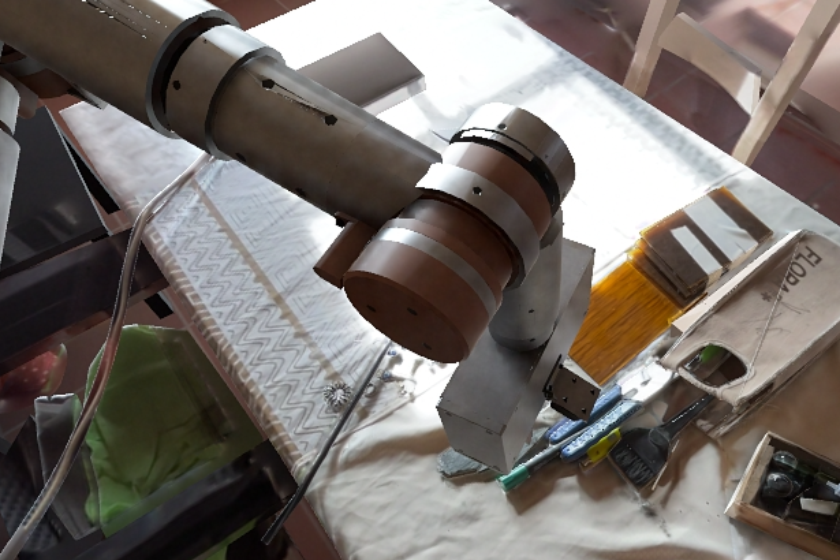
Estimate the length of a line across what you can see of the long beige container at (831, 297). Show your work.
True size: about 14.4 cm
Opposite edges: (734, 275), (806, 368)
Size in pixels = sqrt((806 - 734)^2 + (368 - 275)^2) = 118 px
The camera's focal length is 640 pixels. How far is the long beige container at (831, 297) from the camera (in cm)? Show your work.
Distance = focal length * true size / size in pixels = 640 * 14.4 / 118 = 78.1 cm
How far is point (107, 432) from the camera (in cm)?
106.1
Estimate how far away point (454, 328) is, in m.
0.224
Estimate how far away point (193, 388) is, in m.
1.113
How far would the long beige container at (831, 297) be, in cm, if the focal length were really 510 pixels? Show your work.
Distance = focal length * true size / size in pixels = 510 * 14.4 / 118 = 62.2 cm
